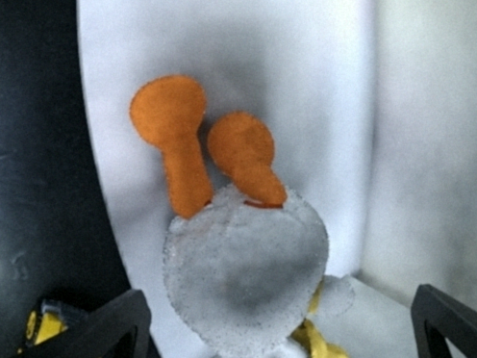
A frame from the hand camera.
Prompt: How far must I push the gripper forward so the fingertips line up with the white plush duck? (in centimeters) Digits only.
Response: 1.2

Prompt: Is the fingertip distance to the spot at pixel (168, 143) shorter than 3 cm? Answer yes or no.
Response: No

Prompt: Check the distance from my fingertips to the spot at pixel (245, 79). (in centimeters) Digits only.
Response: 11.4

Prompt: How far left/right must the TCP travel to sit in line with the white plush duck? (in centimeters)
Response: 1.5 left

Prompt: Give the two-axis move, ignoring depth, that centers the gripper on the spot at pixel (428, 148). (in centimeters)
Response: 10.9 right; 1.5 up

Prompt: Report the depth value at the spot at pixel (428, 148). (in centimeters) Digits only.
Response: 20.6

